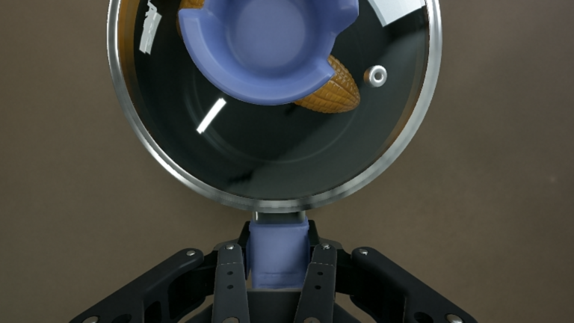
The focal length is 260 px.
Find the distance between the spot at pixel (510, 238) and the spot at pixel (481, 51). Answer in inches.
~6.9 inches.
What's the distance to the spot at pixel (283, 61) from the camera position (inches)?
~4.2 inches.
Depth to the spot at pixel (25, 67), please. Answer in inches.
~8.3 inches.
